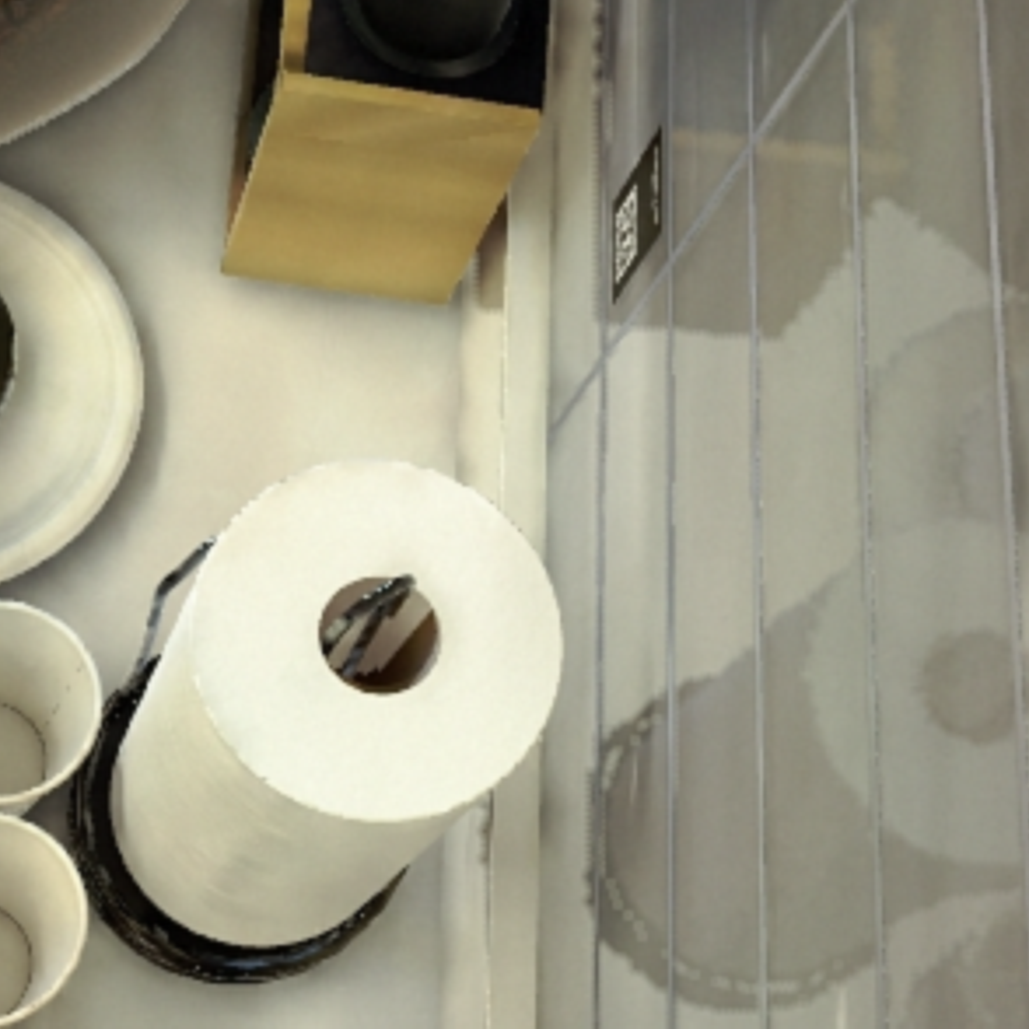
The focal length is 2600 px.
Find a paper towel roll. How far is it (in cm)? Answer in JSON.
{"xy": [239, 740], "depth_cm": 89.8}
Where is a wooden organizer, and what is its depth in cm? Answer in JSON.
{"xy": [320, 204], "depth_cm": 124.0}
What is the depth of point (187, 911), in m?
1.12
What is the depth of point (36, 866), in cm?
110.3
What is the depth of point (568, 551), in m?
1.15
